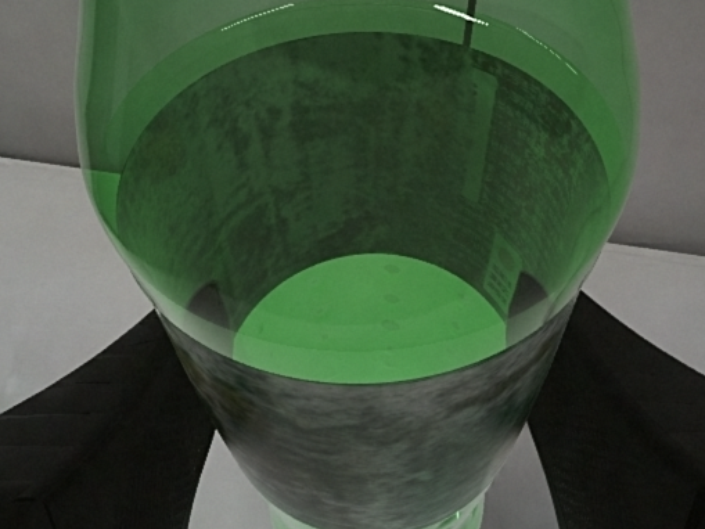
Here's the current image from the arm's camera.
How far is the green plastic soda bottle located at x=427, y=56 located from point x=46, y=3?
28.9 cm
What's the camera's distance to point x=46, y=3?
26.7 cm
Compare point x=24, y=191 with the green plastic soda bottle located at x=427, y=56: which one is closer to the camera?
The green plastic soda bottle located at x=427, y=56
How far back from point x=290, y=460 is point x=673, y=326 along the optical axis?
18.1 cm
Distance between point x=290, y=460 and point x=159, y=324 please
3.2 cm
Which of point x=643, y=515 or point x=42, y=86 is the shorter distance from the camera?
Point x=643, y=515
